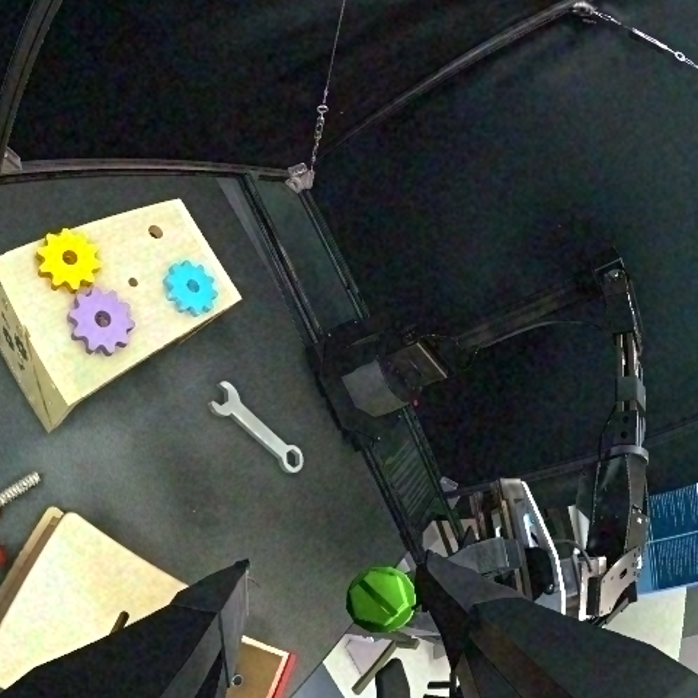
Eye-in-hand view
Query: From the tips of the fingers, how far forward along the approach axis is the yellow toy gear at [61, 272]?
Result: ~17.2 cm
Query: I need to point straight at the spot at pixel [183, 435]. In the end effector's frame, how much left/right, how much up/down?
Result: 15.7 cm left; 10.4 cm down
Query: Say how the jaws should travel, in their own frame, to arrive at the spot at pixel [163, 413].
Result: 17.7 cm left; 7.6 cm down; 31.2 cm forward
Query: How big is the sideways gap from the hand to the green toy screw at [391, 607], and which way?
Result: 2.8 cm right
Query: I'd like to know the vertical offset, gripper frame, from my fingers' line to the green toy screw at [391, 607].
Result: 6.0 cm down
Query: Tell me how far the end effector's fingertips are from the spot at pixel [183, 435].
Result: ~36.8 cm
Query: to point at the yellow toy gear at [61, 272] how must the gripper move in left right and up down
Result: 19.4 cm left; 8.6 cm up
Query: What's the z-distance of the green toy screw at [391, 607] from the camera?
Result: ~14.7 cm
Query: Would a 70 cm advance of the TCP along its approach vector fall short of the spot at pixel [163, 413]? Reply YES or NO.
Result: NO
